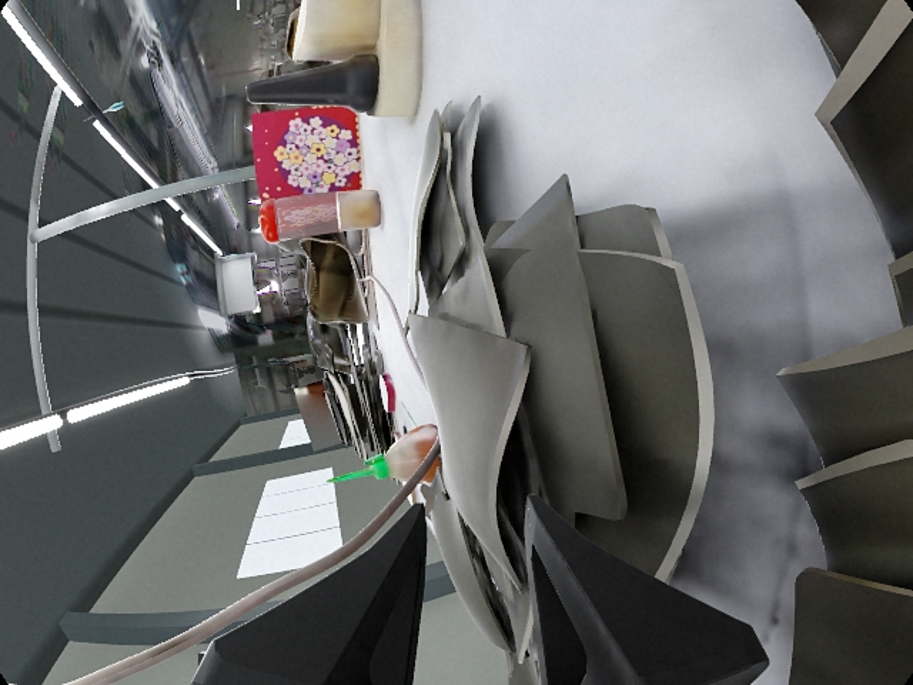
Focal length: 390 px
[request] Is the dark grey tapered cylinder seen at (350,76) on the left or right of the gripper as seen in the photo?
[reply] left
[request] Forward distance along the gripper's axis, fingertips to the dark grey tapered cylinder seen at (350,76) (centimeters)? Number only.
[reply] 27.3
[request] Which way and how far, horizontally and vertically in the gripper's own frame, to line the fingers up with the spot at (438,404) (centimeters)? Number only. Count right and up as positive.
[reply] -2.0, -2.3
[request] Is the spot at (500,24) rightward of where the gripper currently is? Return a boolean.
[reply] True
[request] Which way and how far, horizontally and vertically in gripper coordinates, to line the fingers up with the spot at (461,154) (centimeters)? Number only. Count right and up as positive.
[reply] -0.7, 12.5
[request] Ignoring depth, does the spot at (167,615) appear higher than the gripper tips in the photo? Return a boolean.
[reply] False
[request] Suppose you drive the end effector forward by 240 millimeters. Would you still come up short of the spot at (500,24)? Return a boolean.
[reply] False
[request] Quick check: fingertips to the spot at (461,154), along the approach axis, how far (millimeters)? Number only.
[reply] 160
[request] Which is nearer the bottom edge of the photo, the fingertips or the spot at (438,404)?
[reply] The fingertips
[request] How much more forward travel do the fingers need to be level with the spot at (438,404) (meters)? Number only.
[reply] 0.120
